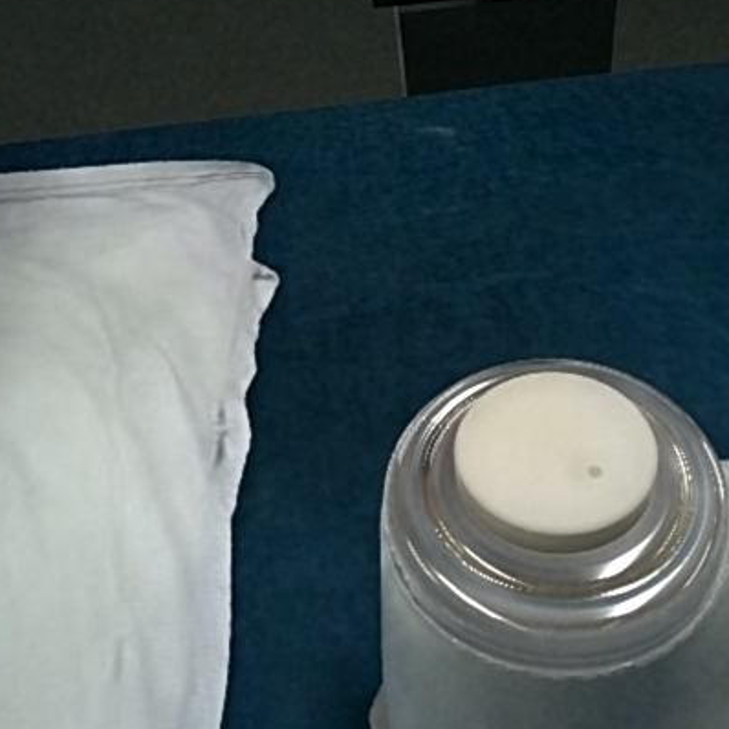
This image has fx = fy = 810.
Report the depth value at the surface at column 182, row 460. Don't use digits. two hundred sixty-eight millimetres
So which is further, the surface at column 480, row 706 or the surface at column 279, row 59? the surface at column 279, row 59
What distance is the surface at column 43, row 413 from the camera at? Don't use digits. two hundred ninety-one millimetres
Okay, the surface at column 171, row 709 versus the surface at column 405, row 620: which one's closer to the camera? the surface at column 405, row 620
